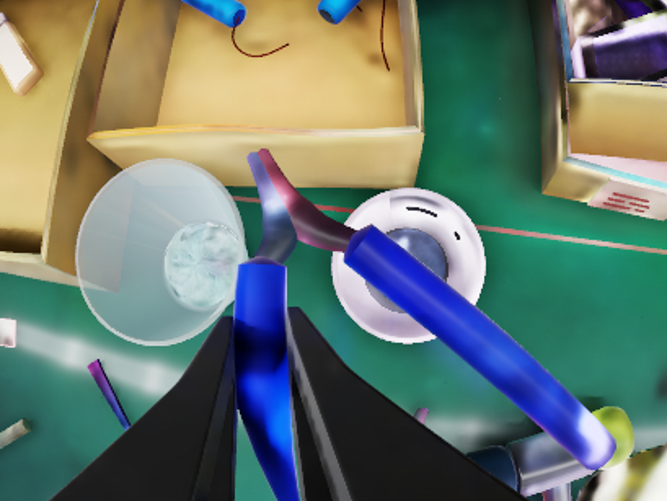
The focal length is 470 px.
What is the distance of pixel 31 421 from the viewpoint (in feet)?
0.747

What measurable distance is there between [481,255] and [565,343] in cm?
6.8

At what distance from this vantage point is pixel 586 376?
20.4 centimetres

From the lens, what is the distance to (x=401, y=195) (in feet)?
0.665

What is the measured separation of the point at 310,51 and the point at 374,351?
15.9 cm

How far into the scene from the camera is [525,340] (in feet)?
0.690

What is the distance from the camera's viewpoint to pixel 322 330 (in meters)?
0.221

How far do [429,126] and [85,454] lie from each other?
258 mm

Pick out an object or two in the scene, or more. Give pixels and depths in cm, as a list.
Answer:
- blue handled cutters [286, 222]: 11.2 cm
- clear cup [154, 243]: 22.3 cm

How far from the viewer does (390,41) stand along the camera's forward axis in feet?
0.770

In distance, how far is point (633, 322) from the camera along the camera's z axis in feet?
0.672

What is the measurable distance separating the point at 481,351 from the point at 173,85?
8.60 inches

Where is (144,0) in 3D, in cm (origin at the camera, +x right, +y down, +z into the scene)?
(-9.9, -13.4, 21.2)

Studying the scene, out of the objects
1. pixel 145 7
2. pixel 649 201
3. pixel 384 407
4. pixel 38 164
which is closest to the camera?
pixel 384 407

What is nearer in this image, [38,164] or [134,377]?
[134,377]

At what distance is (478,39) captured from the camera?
233 mm

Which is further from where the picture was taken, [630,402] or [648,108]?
[630,402]

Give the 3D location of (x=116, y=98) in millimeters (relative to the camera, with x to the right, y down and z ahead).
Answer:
(-105, -73, 202)
